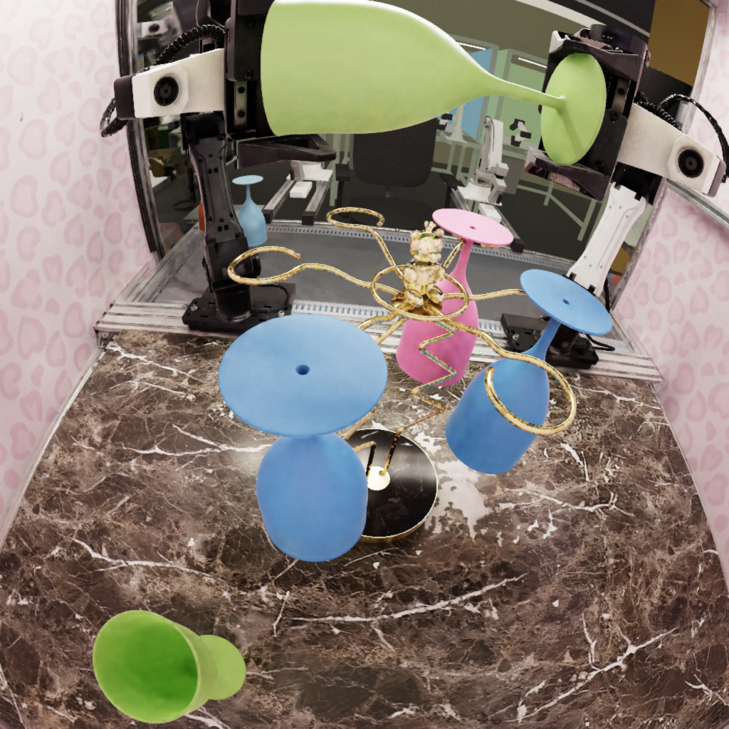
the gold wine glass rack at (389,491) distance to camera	42.3 cm
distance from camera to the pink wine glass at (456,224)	29.8 cm
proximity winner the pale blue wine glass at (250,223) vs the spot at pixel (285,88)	the spot at pixel (285,88)
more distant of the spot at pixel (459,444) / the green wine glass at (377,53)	the spot at pixel (459,444)
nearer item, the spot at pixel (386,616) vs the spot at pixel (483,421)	the spot at pixel (483,421)
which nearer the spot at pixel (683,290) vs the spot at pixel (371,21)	the spot at pixel (371,21)
